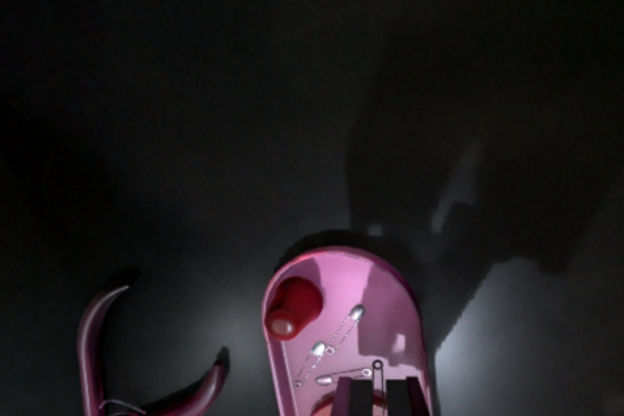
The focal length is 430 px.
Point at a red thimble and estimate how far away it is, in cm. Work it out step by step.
Pixel: (291, 317)
Edges: (267, 332), (315, 283)
Size in pixels = sqrt((315 - 267)^2 + (332 - 283)^2) = 69 px
Actual size: about 2.5 cm
Distance = focal length * actual size / size in pixels = 430 * 2.5 / 69 = 15.6 cm
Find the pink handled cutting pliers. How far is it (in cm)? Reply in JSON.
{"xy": [92, 314], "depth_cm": 18.9}
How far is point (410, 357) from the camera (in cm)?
17.0
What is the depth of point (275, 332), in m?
0.15
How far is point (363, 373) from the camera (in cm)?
17.5
